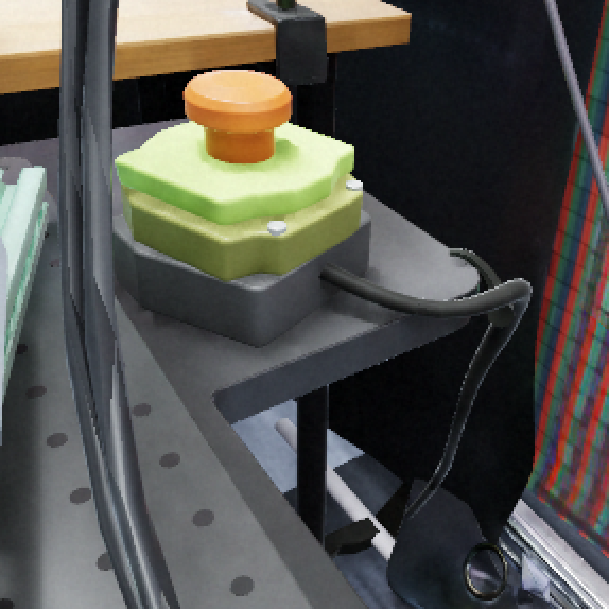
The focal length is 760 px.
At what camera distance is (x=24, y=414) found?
0.861ft

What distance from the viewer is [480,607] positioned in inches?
42.84

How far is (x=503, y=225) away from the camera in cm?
92.0

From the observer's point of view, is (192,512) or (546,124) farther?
(546,124)

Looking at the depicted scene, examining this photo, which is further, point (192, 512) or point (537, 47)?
point (537, 47)

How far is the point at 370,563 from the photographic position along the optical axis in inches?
48.25

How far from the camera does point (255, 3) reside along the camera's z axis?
0.651 meters

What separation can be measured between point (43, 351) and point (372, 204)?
7.36 inches

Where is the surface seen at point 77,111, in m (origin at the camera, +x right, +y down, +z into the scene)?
(-0.044, -0.039, 0.159)

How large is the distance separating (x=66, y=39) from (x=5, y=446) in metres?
0.139

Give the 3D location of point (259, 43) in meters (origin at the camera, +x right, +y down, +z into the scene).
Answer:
(-0.034, -0.216, 0.633)

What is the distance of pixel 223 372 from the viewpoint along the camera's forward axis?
0.974 feet

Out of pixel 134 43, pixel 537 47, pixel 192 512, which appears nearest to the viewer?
pixel 192 512

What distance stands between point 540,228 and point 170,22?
0.478 m

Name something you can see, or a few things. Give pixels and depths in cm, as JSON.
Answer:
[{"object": "stop button", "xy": [281, 196], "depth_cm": 29.0}]

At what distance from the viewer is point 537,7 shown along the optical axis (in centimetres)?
76.6

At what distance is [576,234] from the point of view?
912mm

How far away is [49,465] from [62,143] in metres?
0.119
